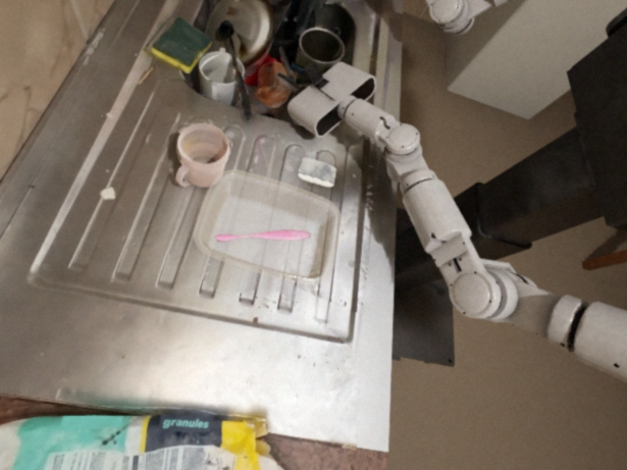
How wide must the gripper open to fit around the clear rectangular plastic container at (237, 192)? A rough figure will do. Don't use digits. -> Sixteen centimetres.
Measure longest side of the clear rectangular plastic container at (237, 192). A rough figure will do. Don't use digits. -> Twenty-three centimetres.
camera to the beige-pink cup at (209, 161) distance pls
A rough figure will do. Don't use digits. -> Sixty-four centimetres.
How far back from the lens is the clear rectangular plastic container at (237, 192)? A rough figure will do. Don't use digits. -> Sixty-one centimetres.
